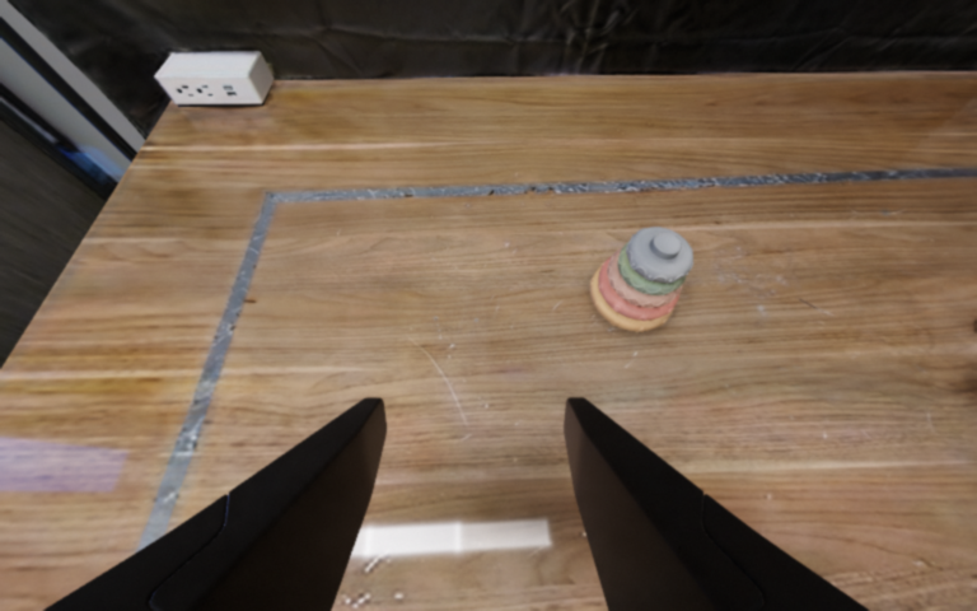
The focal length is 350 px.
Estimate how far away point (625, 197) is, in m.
0.483
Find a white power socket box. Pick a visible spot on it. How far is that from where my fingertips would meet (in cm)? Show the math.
Where the fingertips would meet: at (475, 417), depth: about 8.6 cm
White power socket box: at (214, 85), depth: about 53.9 cm
Ahead = object depth - fingertip depth = 53.9 - 8.6 = 45.3 cm
Right of the fingertips: about -41.5 cm
Down from the fingertips: about -36.2 cm
Straight-line distance = sqrt(ahead^2 + right^2 + down^2) = sqrt(45.3^2 + (-41.5)^2 + (-36.2)^2) = 71.3 cm
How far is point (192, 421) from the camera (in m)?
0.343
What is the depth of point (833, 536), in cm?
30.2
